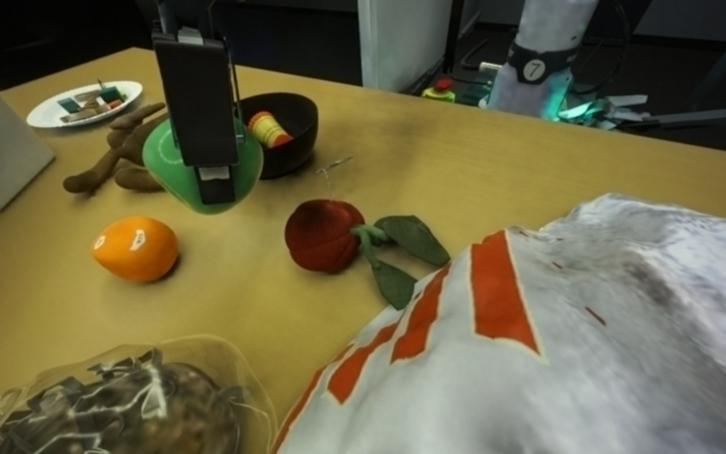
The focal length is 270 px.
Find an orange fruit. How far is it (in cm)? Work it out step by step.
Pixel: (115, 249)
Endpoints: (121, 277), (151, 217)
Apparent size = √((151 - 121)² + (277 - 217)²) = 67 px
Physical size ≈ 6.7 cm
Depth = focal length × physical size / apparent size = 270 × 6.7 / 67 = 27.0 cm
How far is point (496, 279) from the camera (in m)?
0.183
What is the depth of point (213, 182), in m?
0.183
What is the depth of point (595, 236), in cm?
24.3
